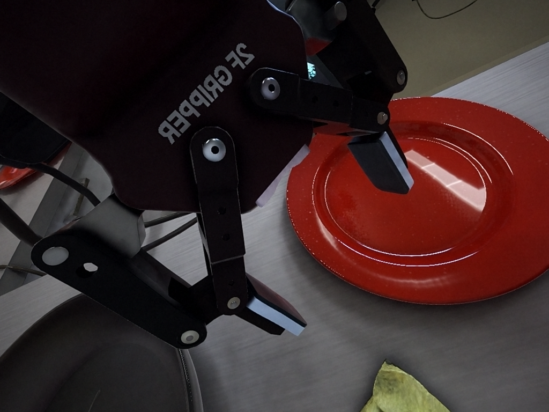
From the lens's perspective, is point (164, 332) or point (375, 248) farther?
point (375, 248)

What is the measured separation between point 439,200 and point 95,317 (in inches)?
16.85

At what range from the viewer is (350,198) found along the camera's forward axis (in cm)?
27.2

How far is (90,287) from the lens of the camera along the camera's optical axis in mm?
65

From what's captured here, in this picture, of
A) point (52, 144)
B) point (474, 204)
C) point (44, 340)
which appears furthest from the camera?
point (44, 340)

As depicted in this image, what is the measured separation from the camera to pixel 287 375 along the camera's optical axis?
0.671ft

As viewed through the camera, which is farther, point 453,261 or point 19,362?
point 19,362

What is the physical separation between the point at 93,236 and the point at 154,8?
0.063 metres

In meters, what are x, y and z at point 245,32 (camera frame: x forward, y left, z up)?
(0.071, 0.009, 0.055)

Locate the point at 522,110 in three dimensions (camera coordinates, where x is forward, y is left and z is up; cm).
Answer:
(25.8, -28.6, 10.9)

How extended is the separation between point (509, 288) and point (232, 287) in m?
0.206

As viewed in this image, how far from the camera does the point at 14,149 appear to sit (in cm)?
11.2

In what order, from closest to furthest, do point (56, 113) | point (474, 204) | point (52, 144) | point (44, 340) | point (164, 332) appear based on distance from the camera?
point (56, 113)
point (164, 332)
point (52, 144)
point (474, 204)
point (44, 340)

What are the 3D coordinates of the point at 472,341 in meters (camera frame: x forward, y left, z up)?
(0.175, -0.154, -0.105)

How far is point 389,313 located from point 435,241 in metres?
0.083

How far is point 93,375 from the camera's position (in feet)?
0.869

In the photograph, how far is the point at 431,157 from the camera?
26.3 centimetres

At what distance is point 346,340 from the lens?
20.3 centimetres

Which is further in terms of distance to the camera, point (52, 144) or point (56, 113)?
point (52, 144)

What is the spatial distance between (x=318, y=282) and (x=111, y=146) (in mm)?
220

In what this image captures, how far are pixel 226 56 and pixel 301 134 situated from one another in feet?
0.116

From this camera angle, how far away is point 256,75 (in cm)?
6.8

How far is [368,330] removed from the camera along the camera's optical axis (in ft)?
0.661
